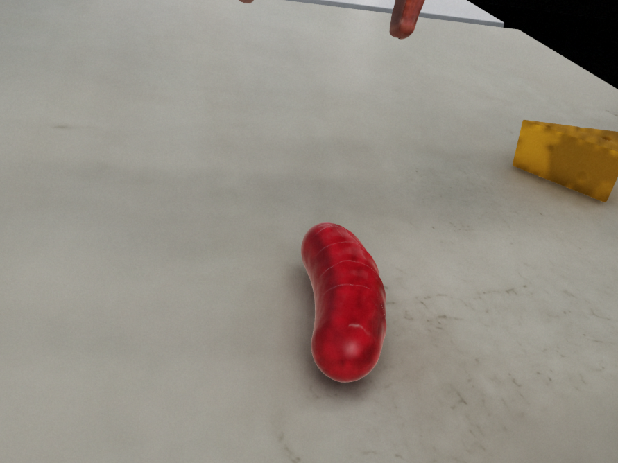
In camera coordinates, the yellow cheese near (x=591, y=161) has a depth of 45.4cm.
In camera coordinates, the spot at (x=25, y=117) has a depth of 43.4cm.
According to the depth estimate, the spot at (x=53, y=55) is 54.6cm from the camera.
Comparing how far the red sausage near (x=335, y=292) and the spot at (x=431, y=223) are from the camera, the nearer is the red sausage near (x=335, y=292).
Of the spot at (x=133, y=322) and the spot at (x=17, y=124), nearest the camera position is the spot at (x=133, y=322).
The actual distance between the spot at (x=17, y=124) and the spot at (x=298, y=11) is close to 47.1cm.
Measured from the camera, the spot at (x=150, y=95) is 50.2cm away.
